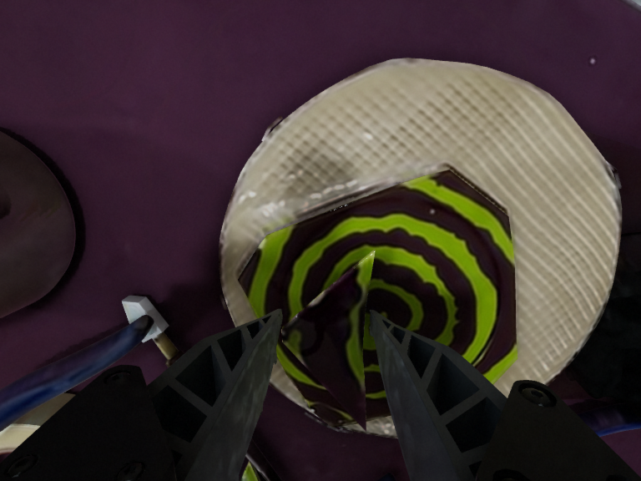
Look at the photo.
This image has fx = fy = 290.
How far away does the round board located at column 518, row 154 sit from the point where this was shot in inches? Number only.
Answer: 5.2
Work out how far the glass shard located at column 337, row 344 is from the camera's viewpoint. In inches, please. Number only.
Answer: 4.7
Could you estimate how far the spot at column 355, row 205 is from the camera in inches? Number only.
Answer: 5.3
